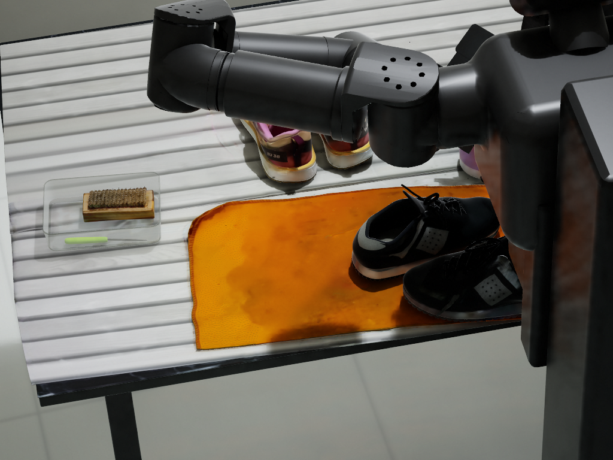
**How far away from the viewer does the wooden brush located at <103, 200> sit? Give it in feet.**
10.7 ft.

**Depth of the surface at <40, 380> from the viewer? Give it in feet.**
10.0 ft.

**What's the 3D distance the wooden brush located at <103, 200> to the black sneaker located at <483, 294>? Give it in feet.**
2.0 ft.

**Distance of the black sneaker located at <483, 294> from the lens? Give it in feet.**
10.0 ft.

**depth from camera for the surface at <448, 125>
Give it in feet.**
8.6 ft.

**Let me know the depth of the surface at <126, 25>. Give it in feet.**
11.9 ft.

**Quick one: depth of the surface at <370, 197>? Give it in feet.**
10.8 ft.

